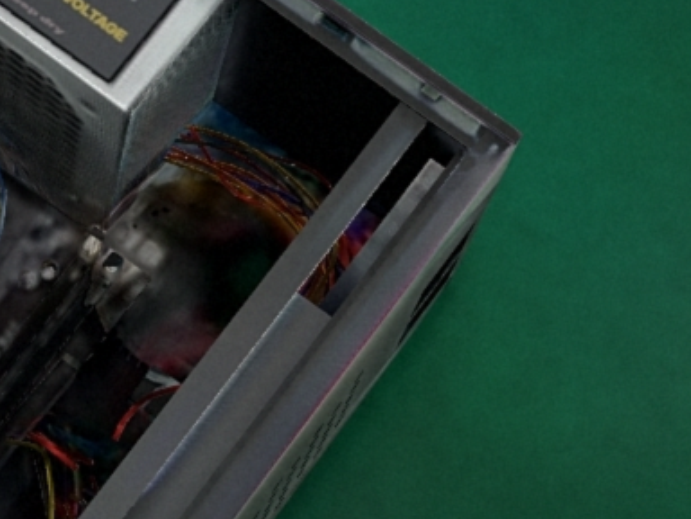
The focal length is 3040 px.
The photo places pixel x=45, y=355 at a depth of 1.33m.
The distance between the camera and pixel x=432, y=262 comes out to 1.24m.
The direct distance between pixel x=26, y=188 and pixel x=45, y=355 works out to 0.08m.
The real-world distance between pixel x=432, y=262 and pixel x=152, y=36 is approximately 0.15m.
Pixel x=47, y=20 is at a depth of 1.23m.
From the lens, pixel x=26, y=188 is about 1.36m away.
Taking depth into account, pixel x=139, y=47 and pixel x=297, y=418 are 0.17m apart.
